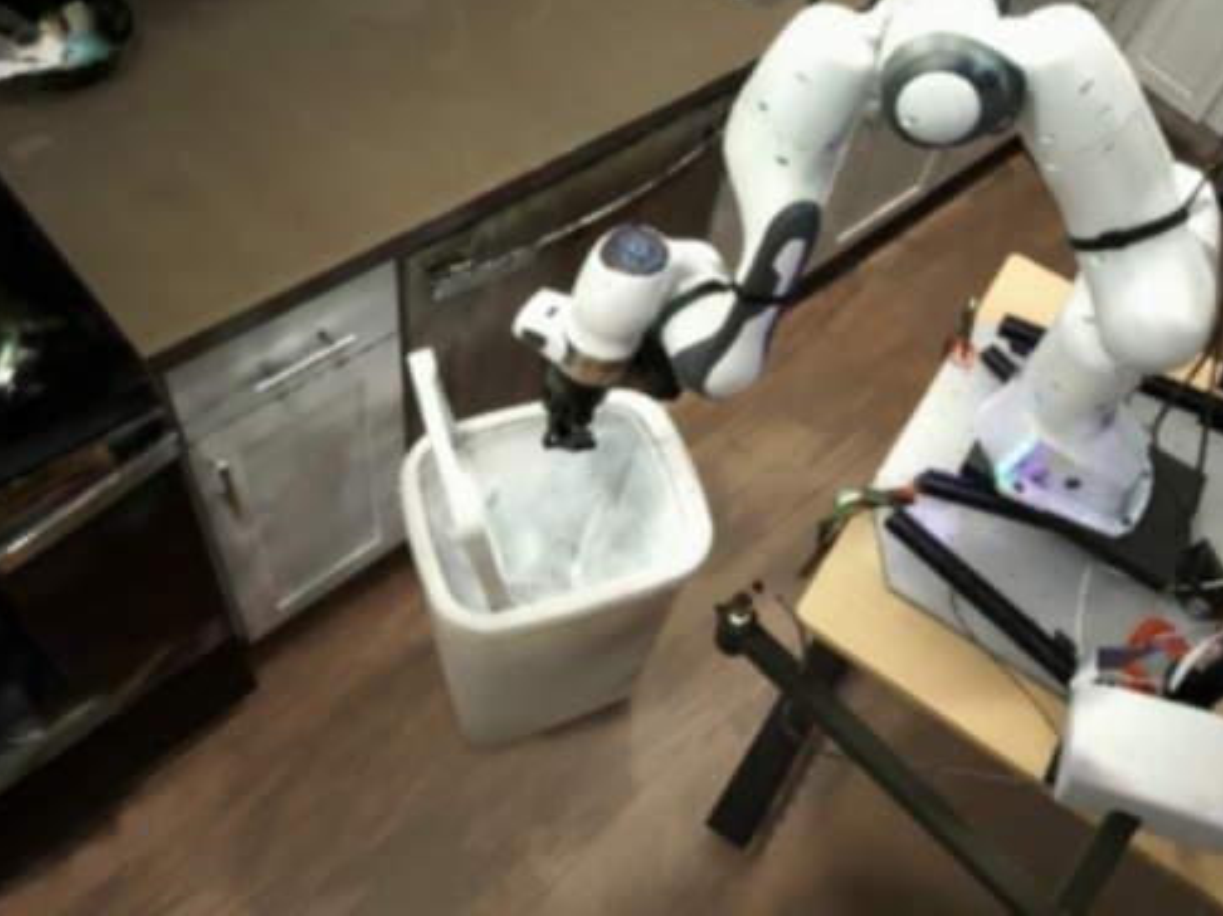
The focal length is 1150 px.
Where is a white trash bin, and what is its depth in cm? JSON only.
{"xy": [547, 529], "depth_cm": 174.5}
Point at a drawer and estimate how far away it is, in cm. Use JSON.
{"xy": [348, 320], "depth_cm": 141.4}
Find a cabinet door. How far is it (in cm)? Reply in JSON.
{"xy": [318, 456], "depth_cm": 159.1}
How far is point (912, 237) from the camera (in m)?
2.84
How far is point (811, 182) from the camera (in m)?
1.08
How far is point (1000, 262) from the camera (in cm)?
285.3
